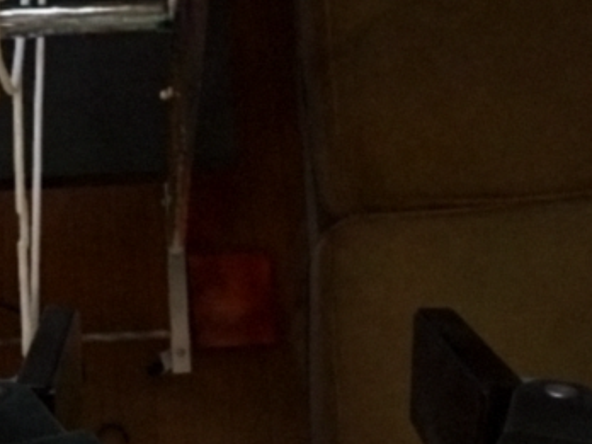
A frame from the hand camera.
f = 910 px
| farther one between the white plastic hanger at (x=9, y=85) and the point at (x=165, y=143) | point at (x=165, y=143) |
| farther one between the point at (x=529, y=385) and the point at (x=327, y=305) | point at (x=327, y=305) |
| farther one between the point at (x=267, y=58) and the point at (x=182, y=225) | point at (x=267, y=58) |
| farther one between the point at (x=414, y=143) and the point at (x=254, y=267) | point at (x=254, y=267) |
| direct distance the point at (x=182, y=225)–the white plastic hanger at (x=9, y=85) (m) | 0.538 |
